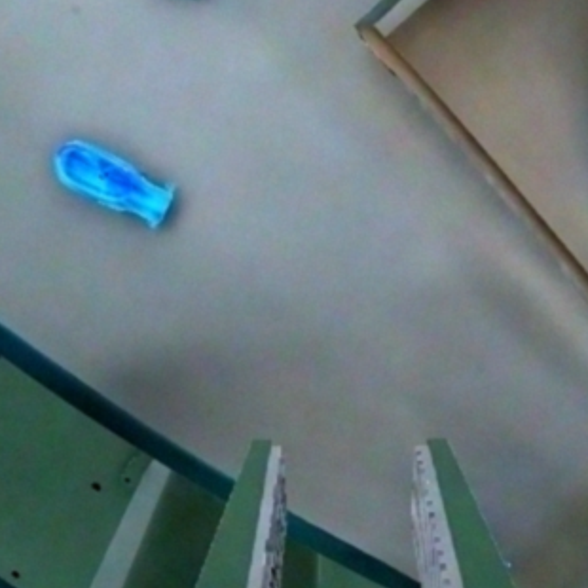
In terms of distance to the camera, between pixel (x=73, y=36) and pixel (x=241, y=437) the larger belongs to pixel (x=241, y=437).
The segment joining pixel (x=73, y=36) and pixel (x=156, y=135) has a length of 48 millimetres.
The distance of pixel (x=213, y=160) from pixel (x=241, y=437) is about 106 millimetres.
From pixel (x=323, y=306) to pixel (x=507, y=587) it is 158 millimetres.
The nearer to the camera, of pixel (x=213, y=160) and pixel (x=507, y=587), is pixel (x=507, y=587).
